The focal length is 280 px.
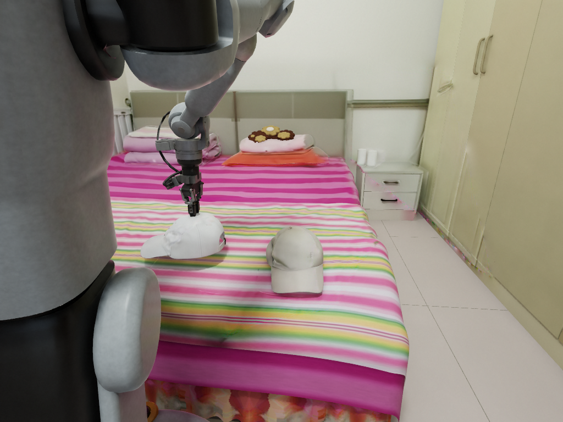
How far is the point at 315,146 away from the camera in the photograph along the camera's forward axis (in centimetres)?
248.2

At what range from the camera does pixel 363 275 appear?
2.742 feet

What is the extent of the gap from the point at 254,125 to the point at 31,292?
2.362 m

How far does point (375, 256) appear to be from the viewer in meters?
0.904

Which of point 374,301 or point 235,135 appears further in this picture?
point 235,135

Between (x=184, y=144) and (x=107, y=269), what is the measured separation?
43.9 cm

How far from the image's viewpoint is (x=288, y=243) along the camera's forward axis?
0.840m

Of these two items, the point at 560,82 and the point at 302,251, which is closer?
the point at 302,251

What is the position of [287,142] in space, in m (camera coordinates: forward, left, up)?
(2.181, -0.045, 0.536)

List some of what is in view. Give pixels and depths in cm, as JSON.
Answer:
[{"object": "beige cap", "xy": [296, 247], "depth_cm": 82.5}, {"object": "wardrobe door", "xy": [502, 121], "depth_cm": 144.1}, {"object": "white cap", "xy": [191, 232], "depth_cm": 83.0}, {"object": "pink pillow", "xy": [268, 143], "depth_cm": 219.2}]

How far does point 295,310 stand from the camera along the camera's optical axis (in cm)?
73.3

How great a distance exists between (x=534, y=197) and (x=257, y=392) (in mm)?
1366

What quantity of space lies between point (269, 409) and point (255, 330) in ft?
0.895

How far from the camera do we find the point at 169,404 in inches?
32.84

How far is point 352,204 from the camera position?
1.402 meters

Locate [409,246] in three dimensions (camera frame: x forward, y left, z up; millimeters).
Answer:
(2006, -913, -257)

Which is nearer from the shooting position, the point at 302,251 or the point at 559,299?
the point at 302,251

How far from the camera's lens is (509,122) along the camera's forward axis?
1.383 metres
